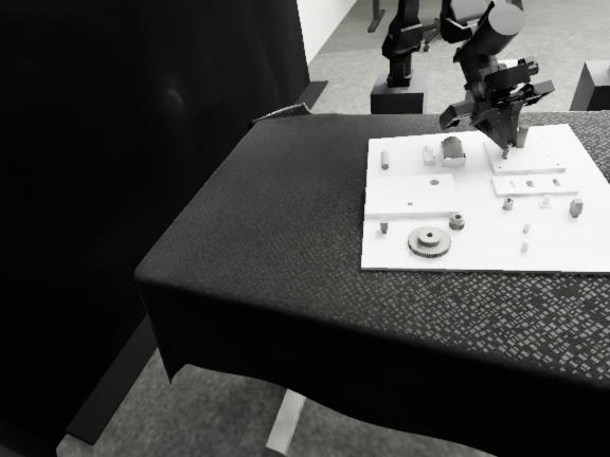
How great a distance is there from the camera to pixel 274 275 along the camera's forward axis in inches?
24.04

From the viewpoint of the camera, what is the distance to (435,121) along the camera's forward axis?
883 millimetres

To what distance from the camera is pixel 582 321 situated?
481 mm

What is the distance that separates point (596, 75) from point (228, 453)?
142.3cm

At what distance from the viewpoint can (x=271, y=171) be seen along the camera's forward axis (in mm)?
839

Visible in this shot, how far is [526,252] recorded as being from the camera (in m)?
0.562

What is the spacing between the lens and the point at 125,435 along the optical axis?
1237 mm

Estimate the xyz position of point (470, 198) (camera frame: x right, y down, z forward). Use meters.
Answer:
(0.283, -0.052, 0.664)

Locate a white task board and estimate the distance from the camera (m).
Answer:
[604,250], 0.545 m

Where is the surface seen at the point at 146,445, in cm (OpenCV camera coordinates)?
(-53.0, 72.4, 120.2)

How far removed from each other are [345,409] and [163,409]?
890 millimetres

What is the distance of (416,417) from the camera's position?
61.6cm

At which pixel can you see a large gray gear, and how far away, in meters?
(441, 240), 0.590 meters

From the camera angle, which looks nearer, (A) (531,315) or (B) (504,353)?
(B) (504,353)

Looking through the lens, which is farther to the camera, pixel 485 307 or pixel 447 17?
pixel 447 17

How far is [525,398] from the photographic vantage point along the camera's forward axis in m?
0.482

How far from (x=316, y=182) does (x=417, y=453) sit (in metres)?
0.855

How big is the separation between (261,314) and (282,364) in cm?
15.1

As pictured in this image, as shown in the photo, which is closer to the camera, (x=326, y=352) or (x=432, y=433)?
(x=326, y=352)
